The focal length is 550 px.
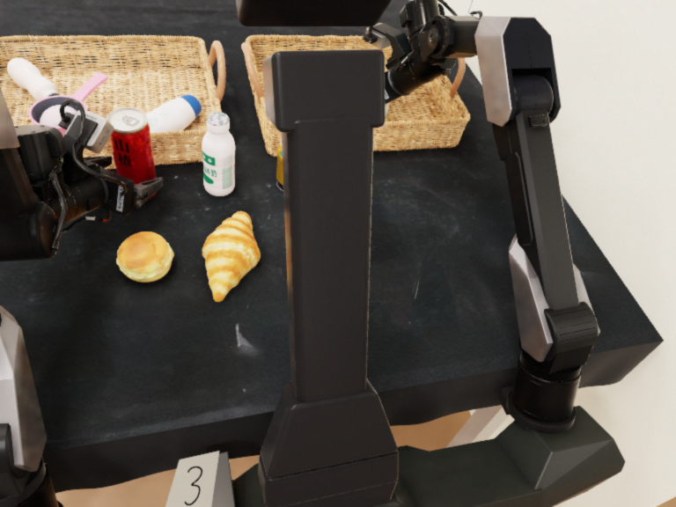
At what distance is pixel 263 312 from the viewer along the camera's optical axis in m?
0.76

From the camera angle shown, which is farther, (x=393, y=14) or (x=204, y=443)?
(x=393, y=14)

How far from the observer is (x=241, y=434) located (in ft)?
2.30

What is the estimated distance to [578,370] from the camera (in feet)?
2.32

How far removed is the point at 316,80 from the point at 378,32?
0.60 meters

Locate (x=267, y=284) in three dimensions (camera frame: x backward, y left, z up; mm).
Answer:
(-792, 101, -45)

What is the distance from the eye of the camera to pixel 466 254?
2.910 ft

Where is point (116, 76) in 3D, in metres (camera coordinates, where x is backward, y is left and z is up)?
(-1.038, 0.415, 0.333)

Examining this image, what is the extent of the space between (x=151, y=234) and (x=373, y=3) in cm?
44.1

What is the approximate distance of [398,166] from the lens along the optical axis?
1002 mm

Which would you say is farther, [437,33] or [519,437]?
[437,33]

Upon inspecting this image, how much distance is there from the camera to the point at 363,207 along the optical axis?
0.47 m

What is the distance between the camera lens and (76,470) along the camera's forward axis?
2.160 feet

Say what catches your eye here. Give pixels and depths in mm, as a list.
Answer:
- white bottle (32, 77): 935 mm
- golden brown croissant (236, 240): 773 mm
- golden brown bun (145, 267): 733 mm

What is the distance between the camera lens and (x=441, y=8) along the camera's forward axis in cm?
93.0

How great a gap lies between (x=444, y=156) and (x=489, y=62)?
0.33m

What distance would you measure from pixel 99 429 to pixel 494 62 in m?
0.65

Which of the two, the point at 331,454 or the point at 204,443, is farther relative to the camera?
the point at 204,443
